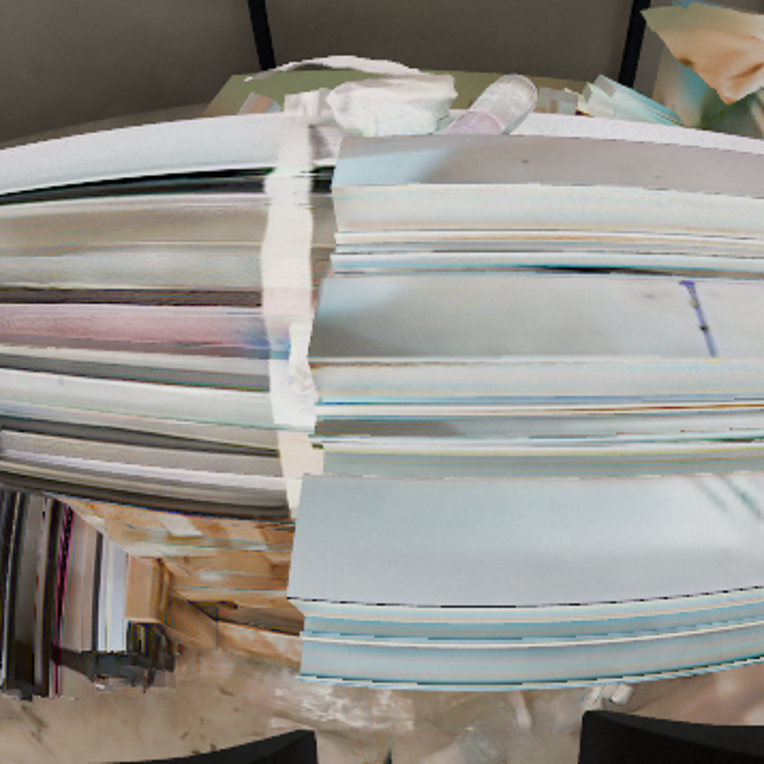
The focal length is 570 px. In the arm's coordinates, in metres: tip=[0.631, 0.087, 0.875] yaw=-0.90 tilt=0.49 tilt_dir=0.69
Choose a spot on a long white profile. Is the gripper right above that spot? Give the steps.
Long white profile: at (499, 593)
Where the gripper would land: (441, 720)
Offset right in the picture ≈ 0.016 m
Offset up in the picture ≈ 0.042 m
Picture right, in the arm's axes = (cos(yaw), sin(yaw)) = (cos(-0.90), sin(-0.90)) = (0.622, -0.783)
Picture up, in the arm's axes = (-sin(yaw), cos(yaw)) = (0.783, 0.622)
Move = offset right × picture right + offset up × picture up = 0.016 × (0.622, -0.783) + 0.042 × (0.783, 0.622) = (0.043, 0.014) m
Target = tip + move = (0.631, 0.087) + (0.043, 0.014) = (0.674, 0.101) m
Length of the move = √(0.043² + 0.014²) = 0.045 m
Lined up (within 0.02 m)? 0.045 ≥ 0.02, so no
